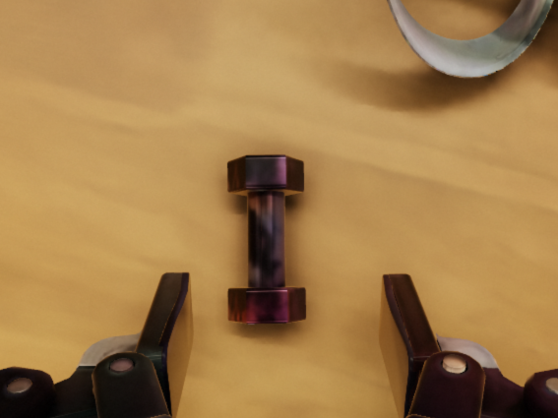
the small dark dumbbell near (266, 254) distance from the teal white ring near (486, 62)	9 cm
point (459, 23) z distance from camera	21 cm
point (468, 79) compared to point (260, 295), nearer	point (260, 295)
